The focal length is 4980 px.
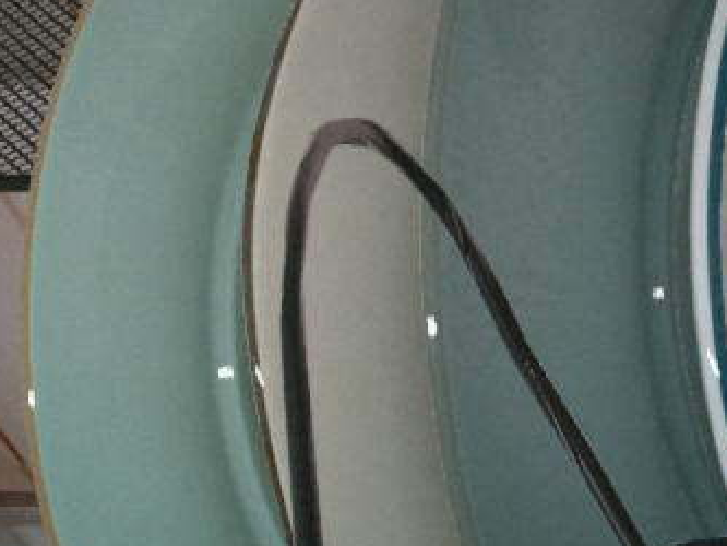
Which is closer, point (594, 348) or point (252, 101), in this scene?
point (594, 348)

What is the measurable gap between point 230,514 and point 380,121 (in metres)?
0.083

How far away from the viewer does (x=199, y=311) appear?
920 mm

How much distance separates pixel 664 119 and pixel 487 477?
7.3cm

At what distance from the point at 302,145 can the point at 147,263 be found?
0.045m

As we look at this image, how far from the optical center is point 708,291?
0.830 meters

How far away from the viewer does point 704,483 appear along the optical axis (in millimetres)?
876

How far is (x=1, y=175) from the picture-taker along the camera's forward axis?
3.814ft

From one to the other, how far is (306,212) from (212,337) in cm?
45.5

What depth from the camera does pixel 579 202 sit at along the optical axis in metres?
0.854

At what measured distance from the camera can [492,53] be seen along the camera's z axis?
2.782 ft

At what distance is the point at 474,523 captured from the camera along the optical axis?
844 millimetres

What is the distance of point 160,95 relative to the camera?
923 mm

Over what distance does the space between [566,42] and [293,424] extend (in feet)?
1.358

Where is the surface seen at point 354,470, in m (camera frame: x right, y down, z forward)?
(-0.002, 0.035, 0.888)

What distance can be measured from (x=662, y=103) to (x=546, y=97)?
27 millimetres

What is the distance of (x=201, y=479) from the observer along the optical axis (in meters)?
0.920

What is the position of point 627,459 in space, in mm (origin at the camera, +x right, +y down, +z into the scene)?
(46, 32, 863)

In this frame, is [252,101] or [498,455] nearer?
[498,455]

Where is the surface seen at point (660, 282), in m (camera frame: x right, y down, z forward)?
(0.052, 0.002, 0.865)
